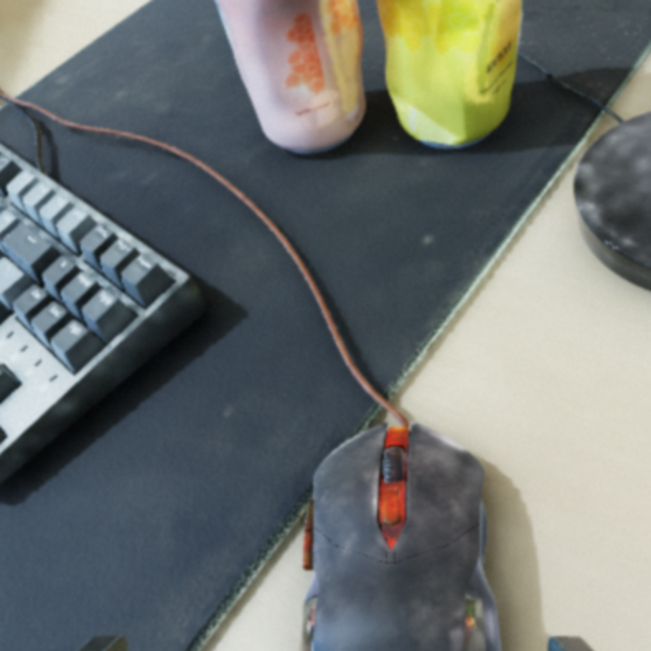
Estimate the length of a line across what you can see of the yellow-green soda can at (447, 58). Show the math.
Actual size ~ 7.0 cm
Edge pixels: (385, 58), (517, 58)
Apparent size = 517 - 385 = 132 px
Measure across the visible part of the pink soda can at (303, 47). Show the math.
Actual size ~ 7.1 cm
Edge pixels: (239, 69), (362, 28)
Apparent size = sqrt((362 - 239)**2 + (69 - 28)**2) = 130 px
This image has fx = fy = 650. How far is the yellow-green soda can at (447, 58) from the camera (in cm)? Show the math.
Distance = focal length * actual size / apparent size = 650 * 7.0 / 132 = 34.5 cm
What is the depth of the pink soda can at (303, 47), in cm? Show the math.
Distance = focal length * actual size / apparent size = 650 * 7.1 / 130 = 35.5 cm
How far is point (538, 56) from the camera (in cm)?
41.0
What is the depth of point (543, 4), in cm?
44.2
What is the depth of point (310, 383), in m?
0.294
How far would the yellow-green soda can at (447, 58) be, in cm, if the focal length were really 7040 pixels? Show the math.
Distance = focal length * actual size / apparent size = 7040 * 7.0 / 132 = 373.3 cm
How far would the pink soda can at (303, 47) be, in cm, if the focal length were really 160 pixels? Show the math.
Distance = focal length * actual size / apparent size = 160 * 7.1 / 130 = 8.7 cm
